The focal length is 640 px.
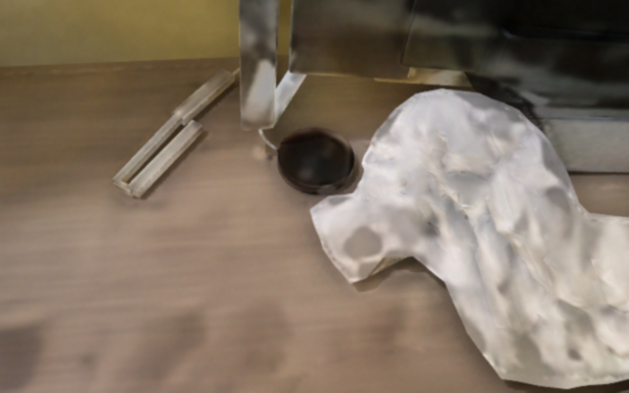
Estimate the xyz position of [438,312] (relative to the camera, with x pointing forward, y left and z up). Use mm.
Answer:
(162, -31, -29)

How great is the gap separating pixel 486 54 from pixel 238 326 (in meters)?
0.09

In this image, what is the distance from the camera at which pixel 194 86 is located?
20.0cm

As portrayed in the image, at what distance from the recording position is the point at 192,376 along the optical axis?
5.91 inches

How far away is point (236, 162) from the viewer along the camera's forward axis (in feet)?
0.60

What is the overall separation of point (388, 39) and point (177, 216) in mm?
72

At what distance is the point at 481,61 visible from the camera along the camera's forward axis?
0.504 feet

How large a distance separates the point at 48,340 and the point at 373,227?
0.272 ft

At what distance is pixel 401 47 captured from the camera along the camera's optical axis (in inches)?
6.13

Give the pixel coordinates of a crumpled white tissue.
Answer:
(462,198)

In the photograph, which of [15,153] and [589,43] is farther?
[15,153]

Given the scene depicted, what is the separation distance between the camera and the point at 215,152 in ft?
0.61

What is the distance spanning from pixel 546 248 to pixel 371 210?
0.140 feet

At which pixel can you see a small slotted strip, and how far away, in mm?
[217, 80], 196 mm

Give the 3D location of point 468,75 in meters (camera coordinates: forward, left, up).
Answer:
(0.162, -0.039, 0.031)

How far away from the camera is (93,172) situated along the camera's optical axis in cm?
18.0

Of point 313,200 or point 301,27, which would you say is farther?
point 313,200

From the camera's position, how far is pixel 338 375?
152 mm
